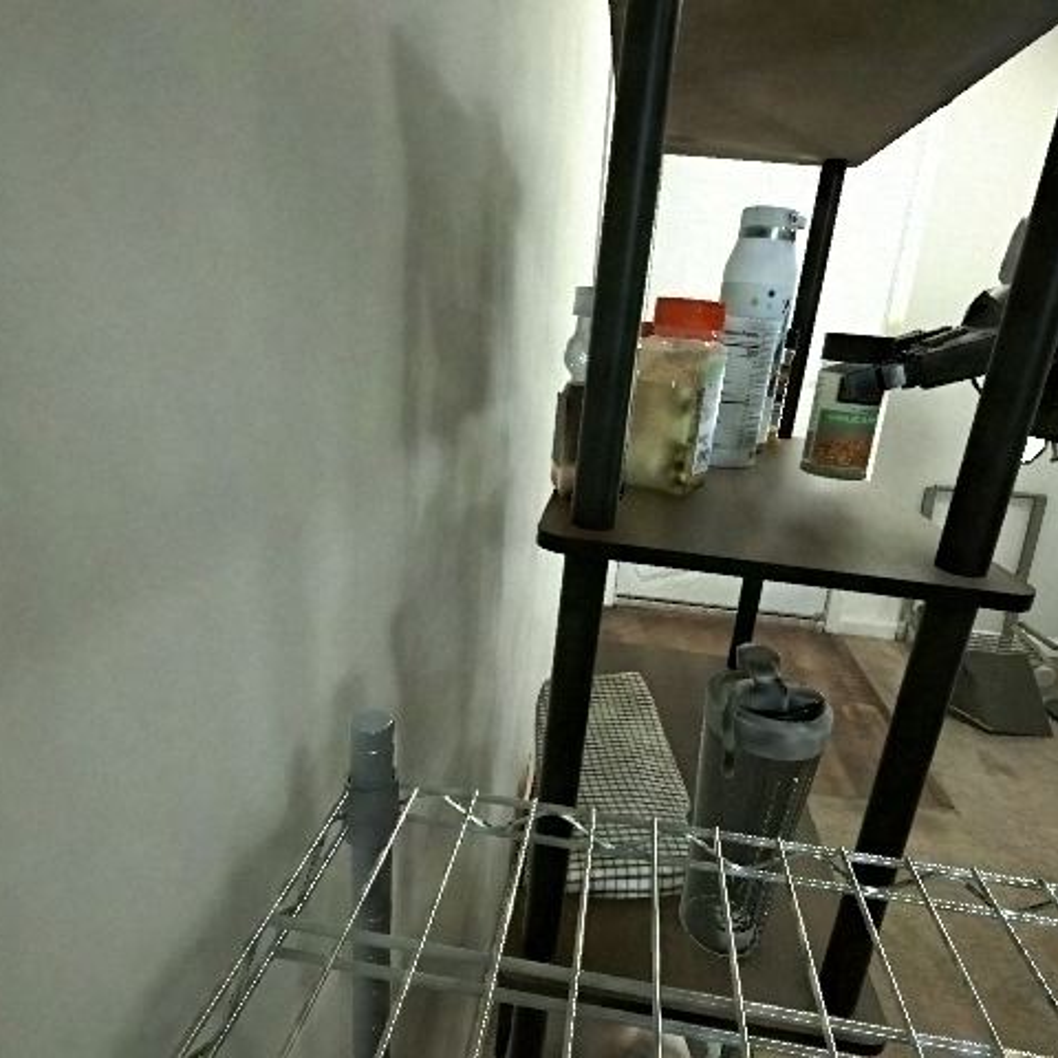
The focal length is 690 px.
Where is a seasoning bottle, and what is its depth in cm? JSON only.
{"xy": [662, 444], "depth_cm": 53.6}
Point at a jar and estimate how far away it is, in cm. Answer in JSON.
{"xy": [836, 419], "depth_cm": 56.3}
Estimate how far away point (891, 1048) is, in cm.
123.0
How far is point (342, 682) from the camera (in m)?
0.418
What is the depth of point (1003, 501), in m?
0.398
